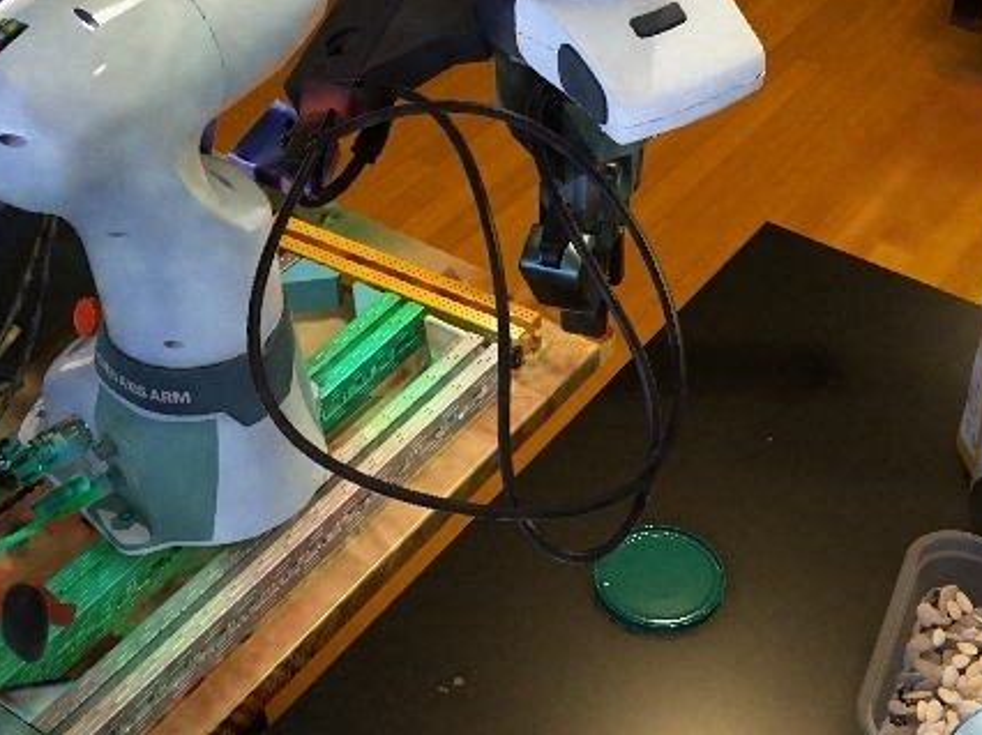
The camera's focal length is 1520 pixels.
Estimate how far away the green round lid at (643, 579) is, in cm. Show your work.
Actual size ≈ 8.8 cm
Opposite edges: (592, 579), (725, 579)
Size in the image = 725 - 592 = 133 px
Distance from the camera = focal length × actual size / size in the image = 1520 × 8.8 / 133 = 100.6 cm
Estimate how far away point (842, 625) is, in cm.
98.8
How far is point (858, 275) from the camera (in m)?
1.269
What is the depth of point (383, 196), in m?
2.617
